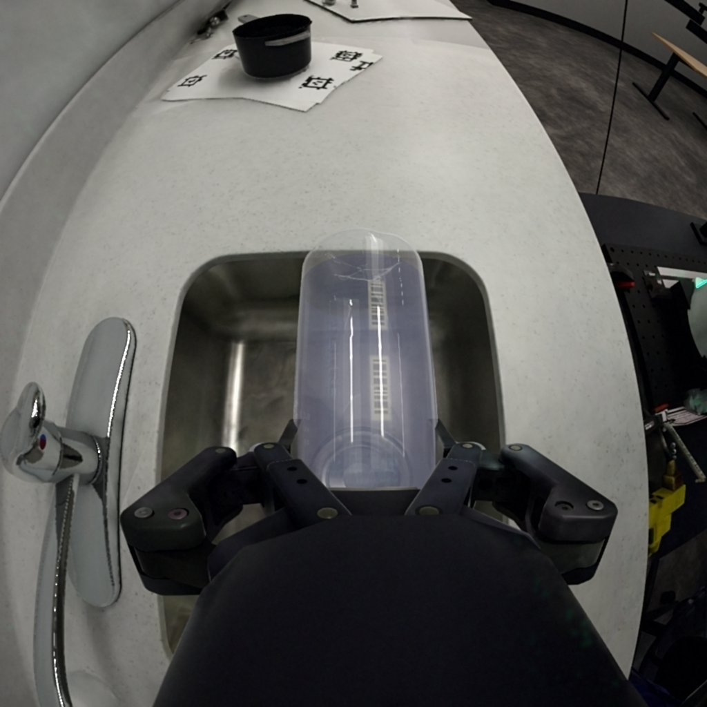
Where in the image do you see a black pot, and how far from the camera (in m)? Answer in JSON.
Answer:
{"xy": [265, 40], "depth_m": 0.324}

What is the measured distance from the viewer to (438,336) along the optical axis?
0.416 m

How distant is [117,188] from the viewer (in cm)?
33.0

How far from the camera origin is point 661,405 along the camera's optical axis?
37.1 centimetres

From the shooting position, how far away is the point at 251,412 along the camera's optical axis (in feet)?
1.290

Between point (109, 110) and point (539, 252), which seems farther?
point (109, 110)

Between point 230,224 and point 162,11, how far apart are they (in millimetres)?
602

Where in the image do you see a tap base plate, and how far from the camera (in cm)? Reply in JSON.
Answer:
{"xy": [111, 351], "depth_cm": 24.9}

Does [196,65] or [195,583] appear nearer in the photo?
[195,583]

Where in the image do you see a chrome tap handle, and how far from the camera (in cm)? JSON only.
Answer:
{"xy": [42, 454], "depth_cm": 14.6}

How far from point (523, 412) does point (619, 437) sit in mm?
102

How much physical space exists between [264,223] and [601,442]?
0.354 metres

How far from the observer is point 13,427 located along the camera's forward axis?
0.448 feet

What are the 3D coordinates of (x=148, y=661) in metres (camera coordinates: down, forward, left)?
(0.255, 0.175, 0.170)

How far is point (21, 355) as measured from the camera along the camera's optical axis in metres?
0.257

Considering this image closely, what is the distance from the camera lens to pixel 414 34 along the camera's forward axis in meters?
0.467

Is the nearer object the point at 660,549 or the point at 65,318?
the point at 65,318

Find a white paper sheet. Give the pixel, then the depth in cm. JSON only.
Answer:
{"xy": [329, 70], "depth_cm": 40.1}

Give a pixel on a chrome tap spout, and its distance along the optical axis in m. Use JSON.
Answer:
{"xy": [56, 536], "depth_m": 0.140}

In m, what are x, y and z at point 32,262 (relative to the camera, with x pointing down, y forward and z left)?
(-0.101, 0.267, 0.355)

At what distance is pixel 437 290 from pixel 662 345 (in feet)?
1.301

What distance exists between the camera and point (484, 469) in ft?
0.400
